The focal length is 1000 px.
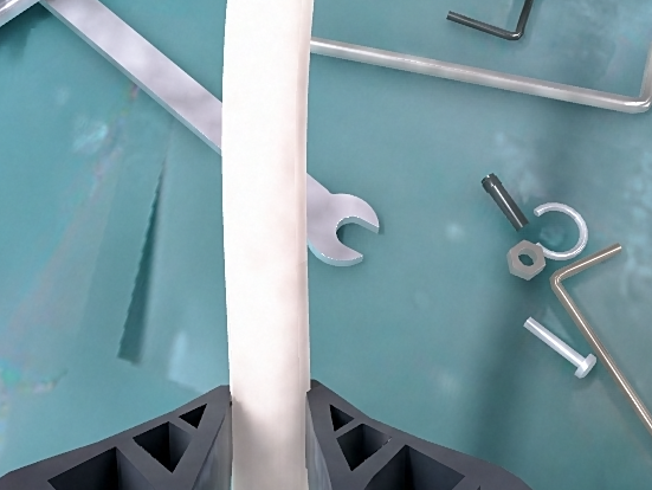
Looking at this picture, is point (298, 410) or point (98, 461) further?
point (298, 410)

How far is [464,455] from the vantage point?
86 mm

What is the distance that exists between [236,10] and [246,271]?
0.027 metres

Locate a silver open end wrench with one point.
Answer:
[102, 33]

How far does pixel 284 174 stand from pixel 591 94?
167mm

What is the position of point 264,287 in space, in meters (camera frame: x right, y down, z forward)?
(-0.007, 0.004, 0.107)

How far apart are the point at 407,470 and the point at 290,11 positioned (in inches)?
1.85

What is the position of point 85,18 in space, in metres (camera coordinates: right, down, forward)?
(-0.061, -0.057, 0.254)

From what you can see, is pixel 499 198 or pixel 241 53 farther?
pixel 499 198

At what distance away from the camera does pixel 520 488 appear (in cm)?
7.7

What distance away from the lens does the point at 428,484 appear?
8.9 centimetres

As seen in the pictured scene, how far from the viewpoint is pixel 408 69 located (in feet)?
0.837

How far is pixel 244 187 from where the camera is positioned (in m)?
0.105

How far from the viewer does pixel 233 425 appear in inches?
4.44

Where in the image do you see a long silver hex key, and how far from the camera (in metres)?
[637, 102], 0.253 metres

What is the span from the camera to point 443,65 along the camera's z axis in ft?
0.833

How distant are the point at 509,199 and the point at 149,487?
0.172 metres

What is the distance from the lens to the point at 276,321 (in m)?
0.108
